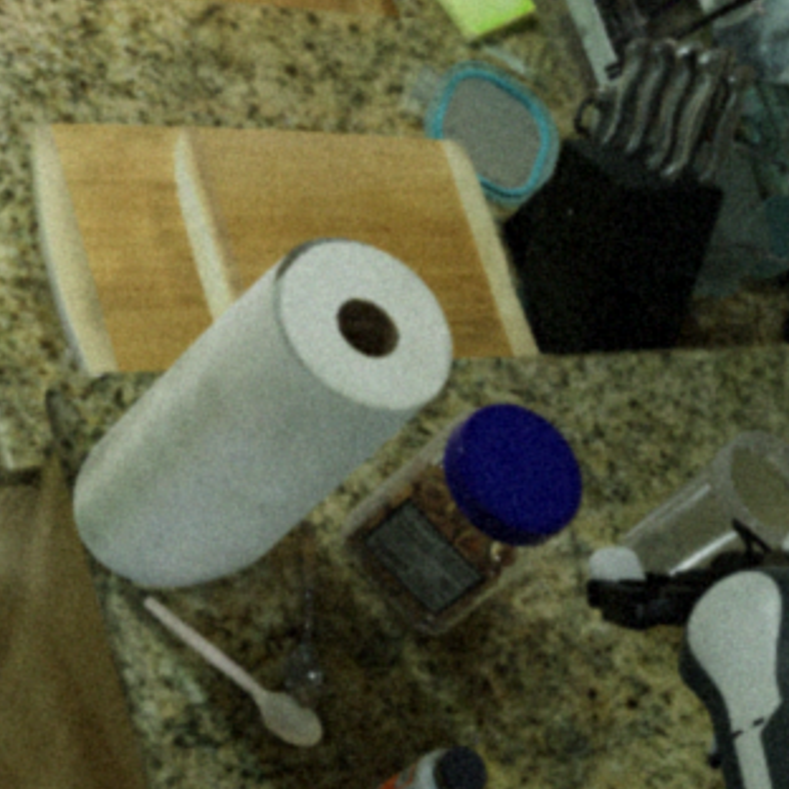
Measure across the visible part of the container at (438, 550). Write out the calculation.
Physical size ≈ 12.0 cm
Opposite edges: (402, 468), (500, 586)
Apparent size = √((500 - 402)² + (586 - 468)²) = 153 px
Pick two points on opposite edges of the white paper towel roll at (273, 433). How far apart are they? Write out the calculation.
Physical size ≈ 14.4 cm
Opposite edges: (188, 349), (331, 491)
Apparent size = √((331 - 188)² + (491 - 349)²) = 202 px
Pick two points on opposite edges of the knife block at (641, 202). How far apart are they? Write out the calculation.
Physical size ≈ 16.8 cm
Opposite edges: (553, 174), (715, 226)
Apparent size = √((715 - 553)² + (226 - 174)²) = 170 px
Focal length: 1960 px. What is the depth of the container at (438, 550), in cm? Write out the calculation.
Depth = focal length × physical size / apparent size = 1960 × 12.0 / 153 = 153.7 cm
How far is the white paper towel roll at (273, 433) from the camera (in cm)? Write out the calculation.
Depth = focal length × physical size / apparent size = 1960 × 14.4 / 202 = 139.7 cm
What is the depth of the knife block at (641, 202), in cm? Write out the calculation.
Depth = focal length × physical size / apparent size = 1960 × 16.8 / 170 = 193.7 cm
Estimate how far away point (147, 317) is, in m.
1.719
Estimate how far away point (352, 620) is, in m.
1.585
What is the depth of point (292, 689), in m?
1.509
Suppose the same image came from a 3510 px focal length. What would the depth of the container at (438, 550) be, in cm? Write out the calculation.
Depth = focal length × physical size / apparent size = 3510 × 12.0 / 153 = 275.3 cm
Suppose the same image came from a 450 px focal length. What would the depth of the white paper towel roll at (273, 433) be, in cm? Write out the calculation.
Depth = focal length × physical size / apparent size = 450 × 14.4 / 202 = 32.1 cm
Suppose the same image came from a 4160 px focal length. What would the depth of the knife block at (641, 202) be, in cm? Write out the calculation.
Depth = focal length × physical size / apparent size = 4160 × 16.8 / 170 = 411.1 cm
